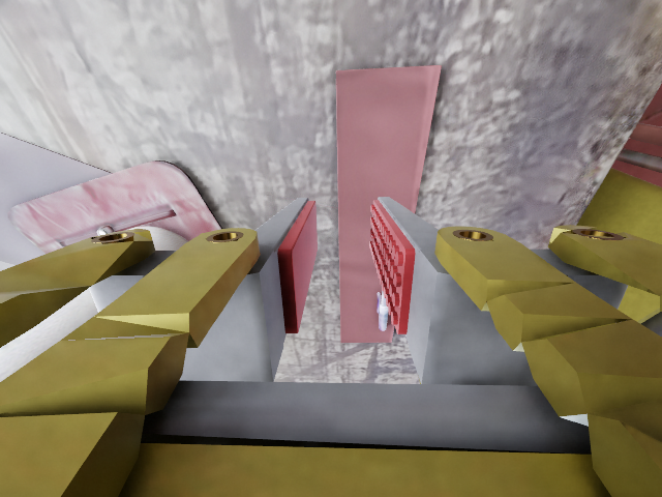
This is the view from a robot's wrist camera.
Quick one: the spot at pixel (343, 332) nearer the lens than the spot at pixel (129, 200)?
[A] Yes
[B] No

[B]

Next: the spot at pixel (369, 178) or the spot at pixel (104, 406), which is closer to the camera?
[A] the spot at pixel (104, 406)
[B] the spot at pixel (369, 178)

[A]

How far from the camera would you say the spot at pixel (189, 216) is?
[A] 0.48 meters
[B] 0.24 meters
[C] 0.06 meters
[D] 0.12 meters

[B]

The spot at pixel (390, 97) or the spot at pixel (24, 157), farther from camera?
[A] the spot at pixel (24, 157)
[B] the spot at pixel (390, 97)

[A]

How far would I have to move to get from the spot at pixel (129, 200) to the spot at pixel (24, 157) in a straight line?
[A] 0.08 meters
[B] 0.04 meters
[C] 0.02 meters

[A]

